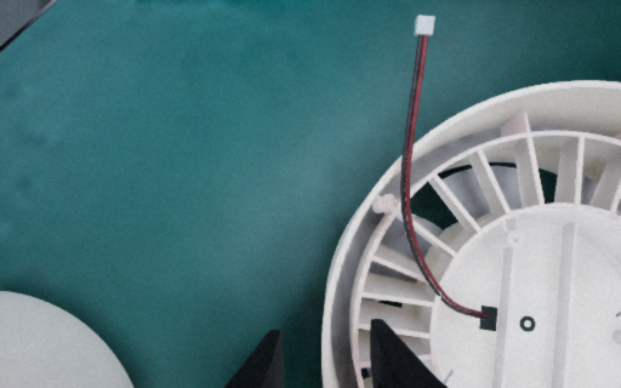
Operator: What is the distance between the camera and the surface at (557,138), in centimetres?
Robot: about 13.3 cm
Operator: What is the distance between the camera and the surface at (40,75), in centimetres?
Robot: about 18.2 cm
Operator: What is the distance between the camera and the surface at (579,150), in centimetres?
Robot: about 12.7 cm
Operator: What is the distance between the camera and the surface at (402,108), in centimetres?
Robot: about 17.8 cm
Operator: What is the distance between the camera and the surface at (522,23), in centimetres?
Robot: about 18.1 cm
